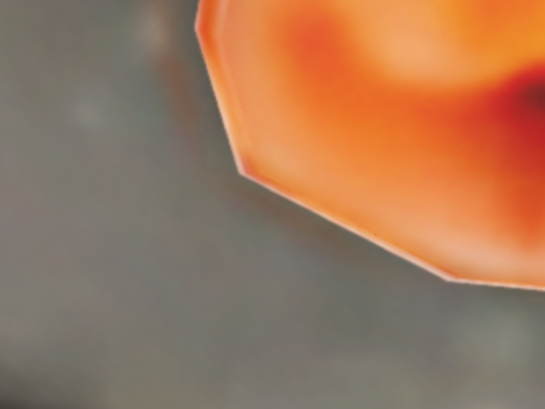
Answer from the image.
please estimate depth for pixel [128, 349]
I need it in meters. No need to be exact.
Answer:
0.12
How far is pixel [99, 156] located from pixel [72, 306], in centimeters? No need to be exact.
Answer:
2
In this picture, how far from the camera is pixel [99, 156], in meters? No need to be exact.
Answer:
0.11
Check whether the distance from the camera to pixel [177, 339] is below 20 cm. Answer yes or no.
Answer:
Yes
